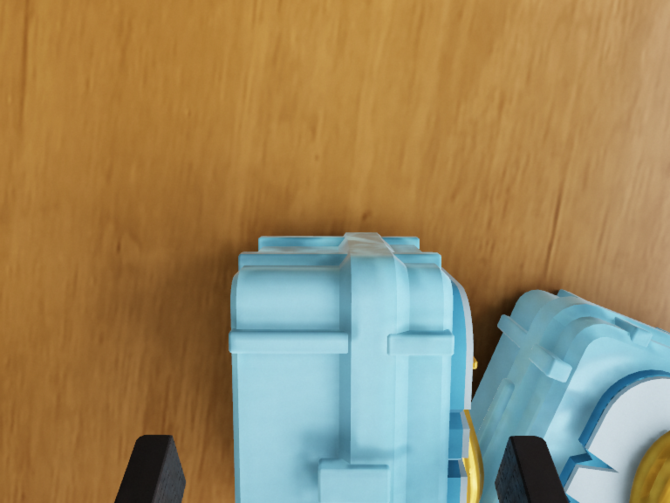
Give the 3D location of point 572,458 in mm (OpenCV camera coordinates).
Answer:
(59, 51, 139)

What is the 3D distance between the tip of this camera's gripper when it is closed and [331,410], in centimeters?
1.1

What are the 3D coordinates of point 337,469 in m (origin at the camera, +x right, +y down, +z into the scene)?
(0.000, 0.047, 0.120)

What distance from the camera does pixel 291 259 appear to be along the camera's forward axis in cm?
13.1

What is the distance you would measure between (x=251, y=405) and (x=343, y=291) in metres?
0.03

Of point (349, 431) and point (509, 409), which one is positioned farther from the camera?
point (509, 409)

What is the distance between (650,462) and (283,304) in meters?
0.09

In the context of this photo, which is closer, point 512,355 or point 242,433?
point 242,433

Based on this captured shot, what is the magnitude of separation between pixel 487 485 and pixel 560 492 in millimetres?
49

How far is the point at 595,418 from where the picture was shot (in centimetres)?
13.7

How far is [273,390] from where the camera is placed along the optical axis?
0.12 m

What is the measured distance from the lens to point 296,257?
0.13 metres

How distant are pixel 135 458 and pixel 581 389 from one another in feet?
0.34

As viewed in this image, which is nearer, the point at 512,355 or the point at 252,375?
the point at 252,375

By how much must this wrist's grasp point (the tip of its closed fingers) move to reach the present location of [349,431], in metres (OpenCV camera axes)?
(0.002, -0.007, 0.001)

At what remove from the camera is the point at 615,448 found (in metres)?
0.14

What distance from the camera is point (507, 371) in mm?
170

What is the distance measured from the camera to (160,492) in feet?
0.36

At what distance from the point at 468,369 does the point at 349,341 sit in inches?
1.12

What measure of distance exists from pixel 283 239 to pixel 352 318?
0.05 metres

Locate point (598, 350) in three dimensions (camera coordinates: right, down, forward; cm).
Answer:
(6.4, 2.4, 13.7)

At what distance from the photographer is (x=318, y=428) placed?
12.4 cm

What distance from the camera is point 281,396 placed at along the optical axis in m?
0.12

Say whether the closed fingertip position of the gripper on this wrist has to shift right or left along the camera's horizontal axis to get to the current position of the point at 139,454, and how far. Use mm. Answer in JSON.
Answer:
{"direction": "left", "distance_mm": 41}
